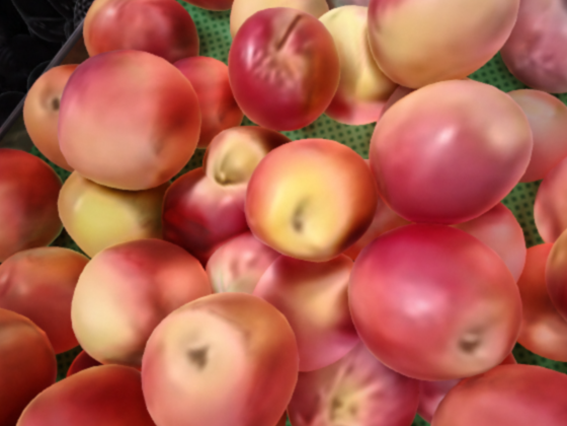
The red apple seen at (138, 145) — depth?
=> 0.221m
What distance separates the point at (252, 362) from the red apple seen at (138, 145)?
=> 0.125m
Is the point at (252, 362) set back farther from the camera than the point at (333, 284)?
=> No
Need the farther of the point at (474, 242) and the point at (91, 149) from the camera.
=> The point at (91, 149)
